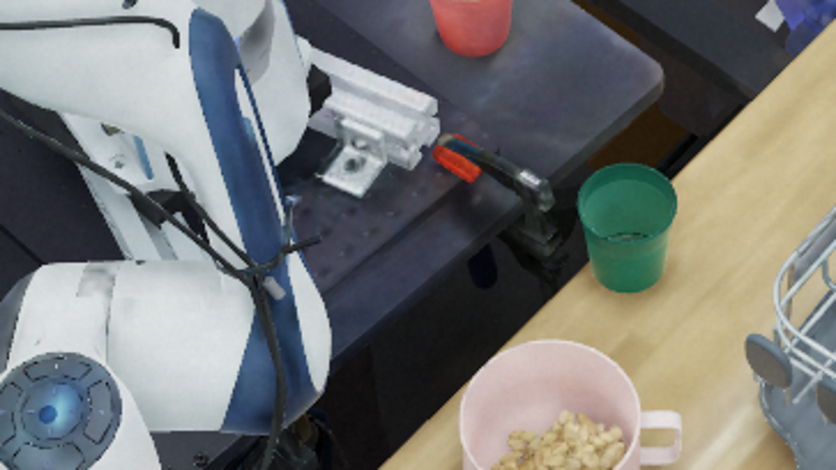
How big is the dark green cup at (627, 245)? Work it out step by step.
True size ≈ 10.1 cm
Endpoints: (627, 163), (627, 294)
Size in the image = 294 - 163 = 131 px
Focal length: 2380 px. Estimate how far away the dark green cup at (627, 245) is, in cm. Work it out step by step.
Distance from the camera = focal length × true size / size in the image = 2380 × 10.1 / 131 = 183.5 cm
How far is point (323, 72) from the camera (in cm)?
182.1
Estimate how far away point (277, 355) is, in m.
1.288
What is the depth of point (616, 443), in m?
1.707
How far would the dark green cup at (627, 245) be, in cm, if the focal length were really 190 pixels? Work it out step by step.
Distance from the camera = focal length × true size / size in the image = 190 × 10.1 / 131 = 14.6 cm
